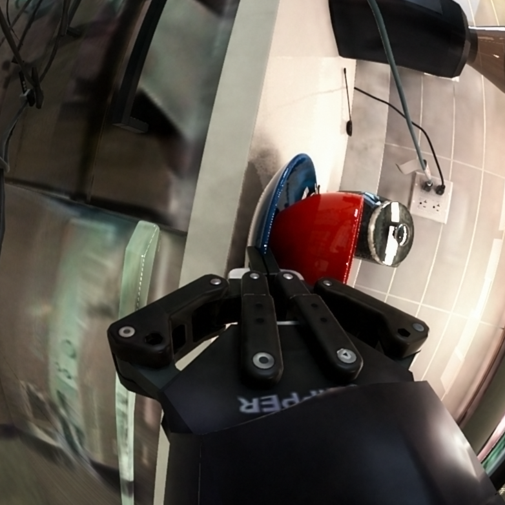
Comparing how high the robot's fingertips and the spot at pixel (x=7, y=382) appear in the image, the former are higher.
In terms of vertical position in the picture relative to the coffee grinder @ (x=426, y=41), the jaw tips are further down.
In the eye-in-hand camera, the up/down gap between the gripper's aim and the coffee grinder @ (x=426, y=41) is 25.9 cm up.
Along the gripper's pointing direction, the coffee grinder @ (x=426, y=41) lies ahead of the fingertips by 18.0 cm.
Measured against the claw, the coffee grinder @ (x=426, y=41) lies right.
